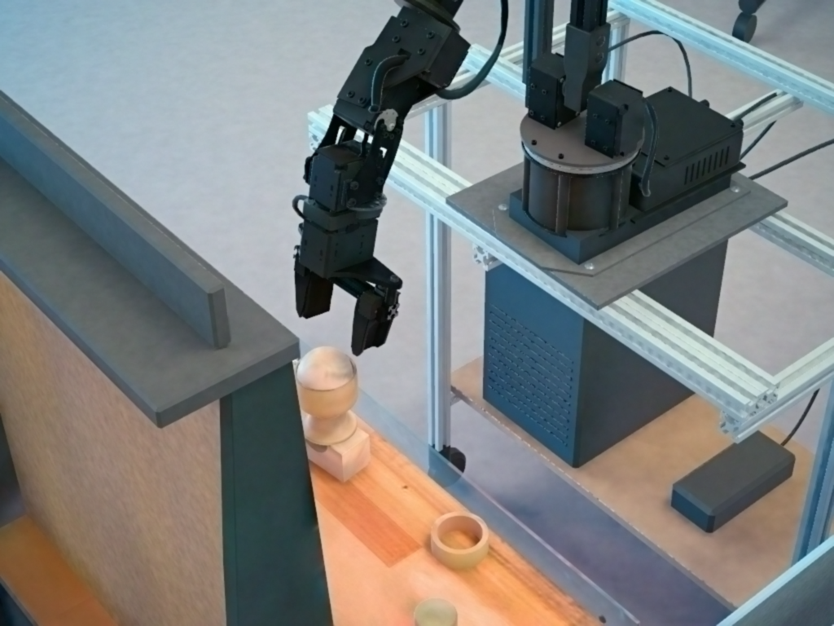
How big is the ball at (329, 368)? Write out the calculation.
Actual size ≈ 3.9 cm
Edges: (298, 368), (352, 368)
Size in the image = 352 - 298 = 54 px
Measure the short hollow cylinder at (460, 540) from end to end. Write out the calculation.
Actual size ≈ 4.0 cm
Edges: (431, 540), (488, 540)
Size in the image = 488 - 431 = 57 px
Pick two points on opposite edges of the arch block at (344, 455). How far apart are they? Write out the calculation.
Actual size ≈ 4.4 cm
Edges: (314, 462), (369, 450)
Size in the image = √((369 - 314)² + (462 - 450)²) = 56 px
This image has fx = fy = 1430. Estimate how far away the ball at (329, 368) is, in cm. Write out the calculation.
Depth = focal length · actual size / size in the image = 1430 · 3.9 / 54 = 103.3 cm
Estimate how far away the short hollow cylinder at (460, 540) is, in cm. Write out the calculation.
Depth = focal length · actual size / size in the image = 1430 · 4.0 / 57 = 100.4 cm
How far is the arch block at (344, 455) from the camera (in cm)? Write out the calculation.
Depth = focal length · actual size / size in the image = 1430 · 4.4 / 56 = 112.4 cm
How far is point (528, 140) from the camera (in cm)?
113.0
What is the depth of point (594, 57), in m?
1.09
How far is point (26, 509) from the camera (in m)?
1.04
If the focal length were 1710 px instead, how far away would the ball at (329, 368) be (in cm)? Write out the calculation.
Depth = focal length · actual size / size in the image = 1710 · 3.9 / 54 = 123.5 cm
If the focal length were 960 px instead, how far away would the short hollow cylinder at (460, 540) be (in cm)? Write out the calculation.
Depth = focal length · actual size / size in the image = 960 · 4.0 / 57 = 67.4 cm
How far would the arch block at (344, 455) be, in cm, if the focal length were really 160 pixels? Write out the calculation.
Depth = focal length · actual size / size in the image = 160 · 4.4 / 56 = 12.6 cm
